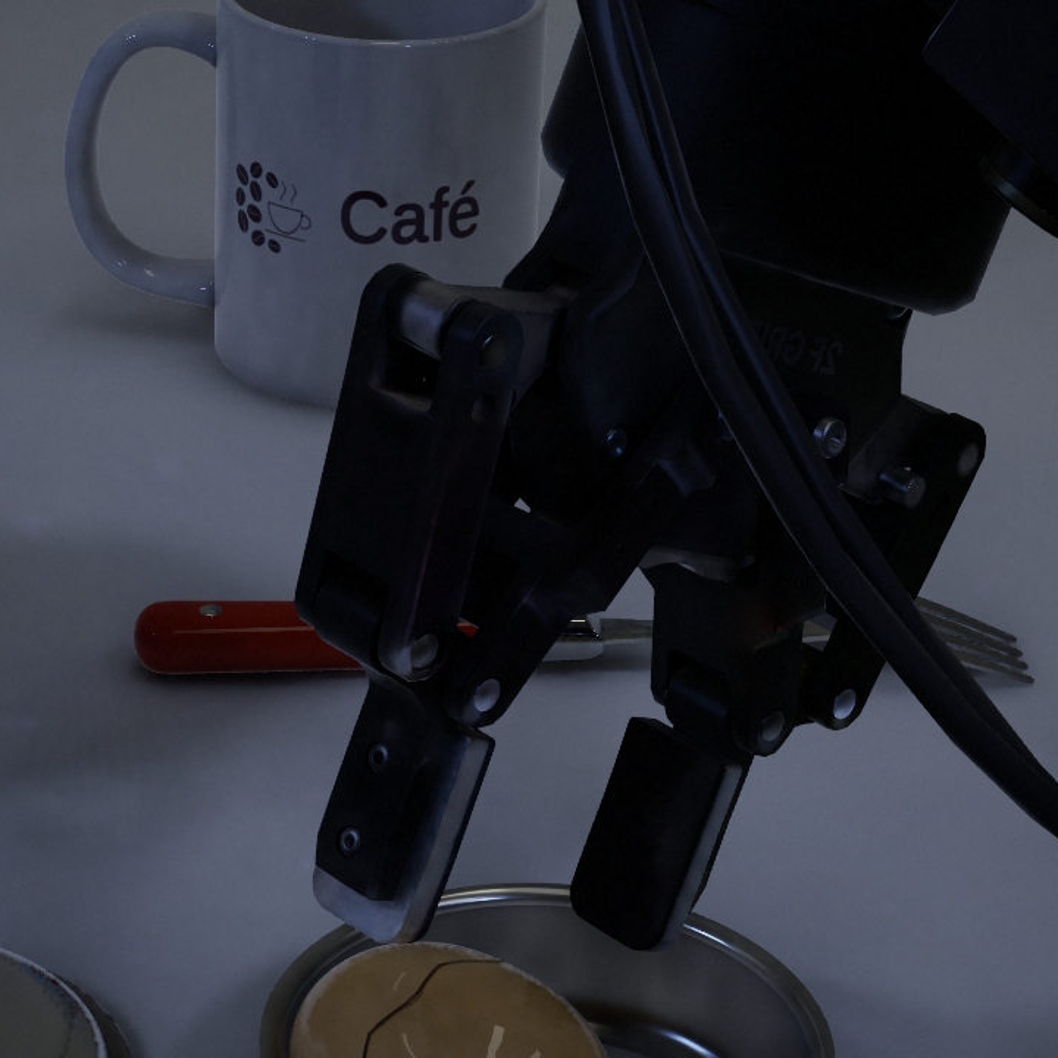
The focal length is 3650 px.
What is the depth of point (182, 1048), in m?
0.665
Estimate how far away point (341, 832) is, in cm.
57.8
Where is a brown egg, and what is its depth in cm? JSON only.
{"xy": [341, 1023], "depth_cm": 60.7}
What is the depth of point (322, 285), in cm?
89.2
